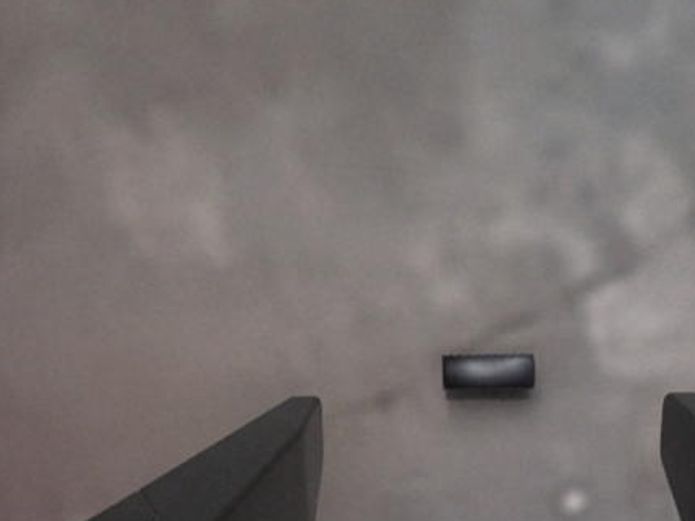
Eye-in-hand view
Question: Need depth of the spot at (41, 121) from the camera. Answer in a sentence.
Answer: The distance between the lens and the spot at (41, 121) is 5.1 in.

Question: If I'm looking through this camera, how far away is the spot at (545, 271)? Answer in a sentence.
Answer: Looking through the camera, the spot at (545, 271) is about 5.0 in away.

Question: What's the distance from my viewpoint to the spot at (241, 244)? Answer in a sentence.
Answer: The picture puts the spot at (241, 244) at a depth of 5.1 in.

